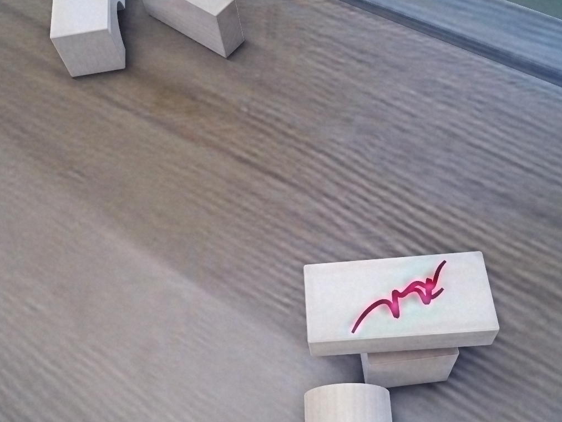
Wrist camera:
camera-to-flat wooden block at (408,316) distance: 8.1 inches
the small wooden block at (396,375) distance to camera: 8.9 inches
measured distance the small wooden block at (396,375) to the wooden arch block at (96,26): 8.6 inches
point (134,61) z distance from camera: 13.4 inches
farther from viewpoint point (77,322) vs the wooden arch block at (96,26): the wooden arch block at (96,26)
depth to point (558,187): 10.9 inches
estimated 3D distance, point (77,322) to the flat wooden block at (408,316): 5.6 inches
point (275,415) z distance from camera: 9.4 inches
